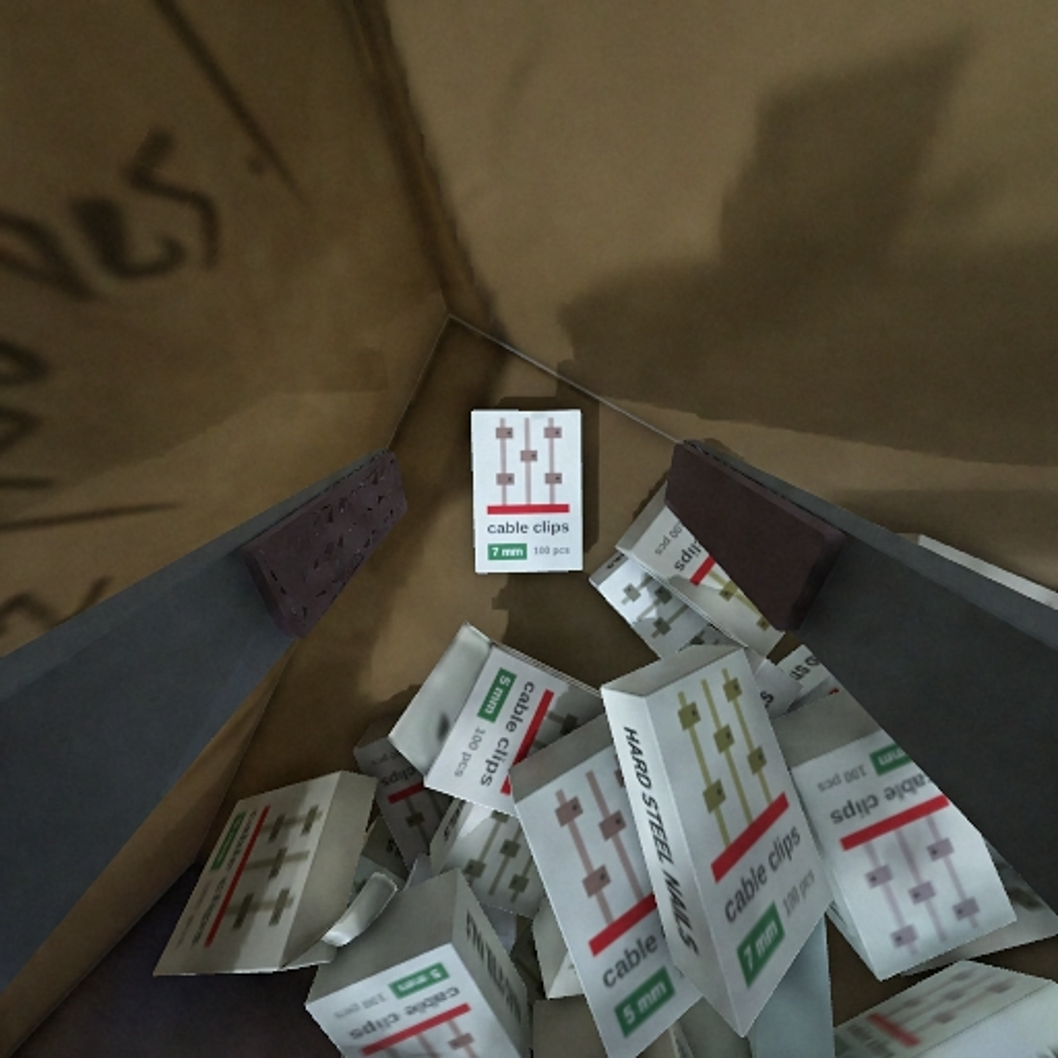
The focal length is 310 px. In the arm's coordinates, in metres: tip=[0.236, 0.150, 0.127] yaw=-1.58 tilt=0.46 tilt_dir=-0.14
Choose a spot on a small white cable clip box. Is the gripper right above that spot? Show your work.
Small white cable clip box: at (521, 494)
Going straight down, the gripper lands at: (526, 493)
Gap right in the image: about -0.003 m
Gap up in the image: about -0.001 m
Image right, in the arm's axes = (cos(yaw), sin(yaw)) = (cos(-1.58), sin(-1.58)) = (-0.009, -1.000)
Image up, in the arm's axes = (-sin(yaw), cos(yaw)) = (1.000, -0.009)
Move = gap right * image right + gap up * image up = -0.003 * (-0.009, -1.000) + (-0.001) * (1.000, -0.009) = (-0.001, 0.003) m
Target = tip + move = (0.236, 0.150) + (-0.001, 0.003) = (0.235, 0.153) m
Distance to move = sqrt((-0.001)^2 + 0.003^2) = 0.003 m
Lined up (within 0.02 m)? 0.003 < 0.02, so yes
